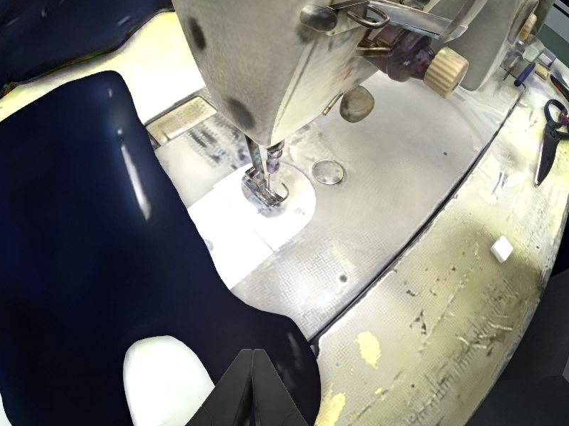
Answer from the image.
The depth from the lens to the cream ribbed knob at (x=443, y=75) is 9.1 cm.
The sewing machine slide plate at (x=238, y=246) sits 19.4 cm from the camera.
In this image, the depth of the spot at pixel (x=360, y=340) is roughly 17.0 cm.
